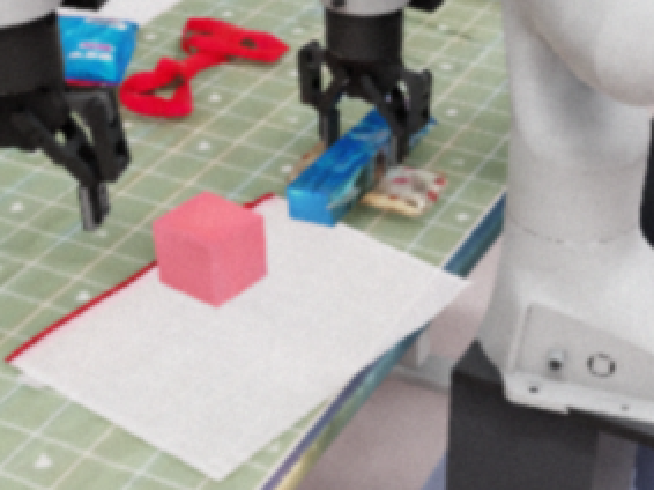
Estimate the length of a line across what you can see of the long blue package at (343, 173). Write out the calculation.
True size ~ 5.9 cm
Endpoints: (324, 152), (364, 196)
Size in the image = sqrt((364 - 324)**2 + (196 - 152)**2) = 59 px
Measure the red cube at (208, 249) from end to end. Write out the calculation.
True size ~ 9.9 cm
Endpoints: (155, 252), (265, 246)
Size in the image = sqrt((265 - 155)**2 + (252 - 246)**2) = 110 px
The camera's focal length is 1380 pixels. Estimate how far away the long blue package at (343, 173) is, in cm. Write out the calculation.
Distance from the camera = focal length * true size / size in the image = 1380 * 5.9 / 59 = 138.0 cm
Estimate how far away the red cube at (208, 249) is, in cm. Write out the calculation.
Distance from the camera = focal length * true size / size in the image = 1380 * 9.9 / 110 = 124.2 cm
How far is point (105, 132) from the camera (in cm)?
90.6
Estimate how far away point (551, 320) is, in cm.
112.3
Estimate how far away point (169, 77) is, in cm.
156.6
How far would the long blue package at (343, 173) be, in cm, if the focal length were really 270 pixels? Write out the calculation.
Distance from the camera = focal length * true size / size in the image = 270 * 5.9 / 59 = 27.0 cm
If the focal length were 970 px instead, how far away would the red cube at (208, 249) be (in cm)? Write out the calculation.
Distance from the camera = focal length * true size / size in the image = 970 * 9.9 / 110 = 87.3 cm
